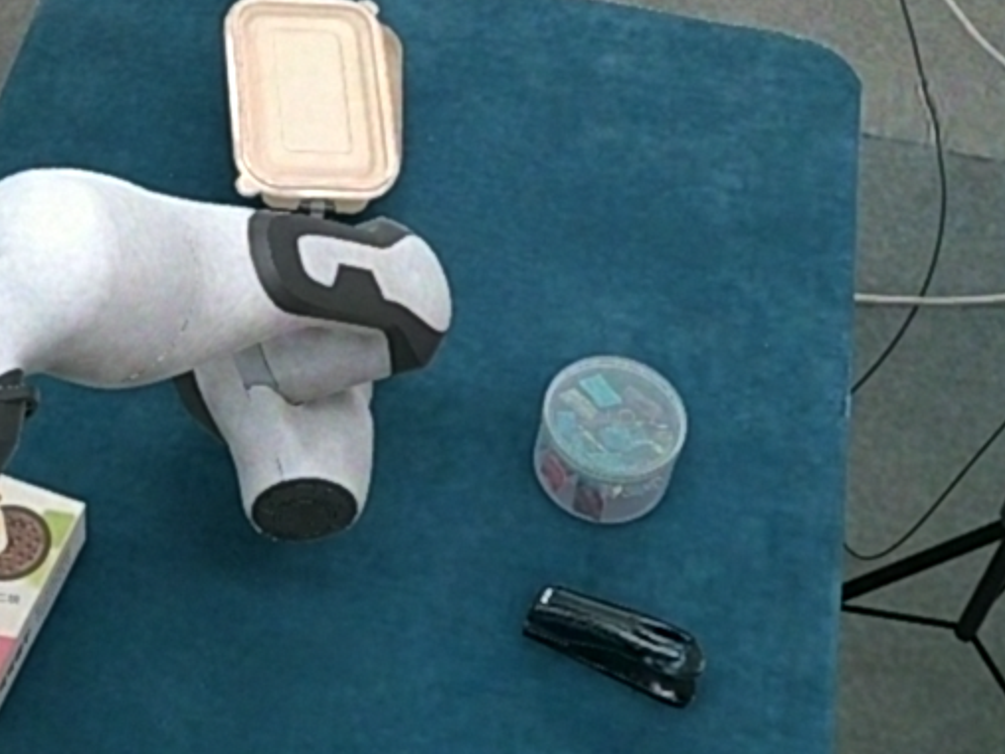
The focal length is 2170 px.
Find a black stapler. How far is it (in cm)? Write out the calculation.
Location: (606, 648)
Edge pixels: (532, 599), (696, 677)
Size in the image = sqrt((696 - 532)^2 + (677 - 599)^2) = 182 px
True size: about 11.8 cm
Depth = focal length * true size / size in the image = 2170 * 11.8 / 182 = 140.7 cm
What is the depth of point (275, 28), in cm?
172.3
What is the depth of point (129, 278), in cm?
108.5
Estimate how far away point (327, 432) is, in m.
1.395
